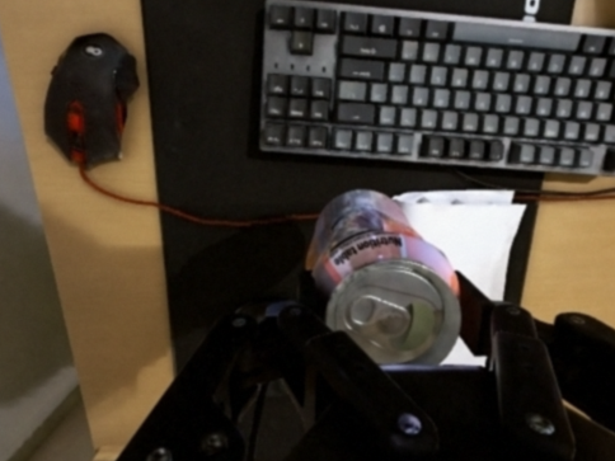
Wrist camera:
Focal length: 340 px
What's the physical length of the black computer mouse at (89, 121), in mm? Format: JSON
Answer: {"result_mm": 122}
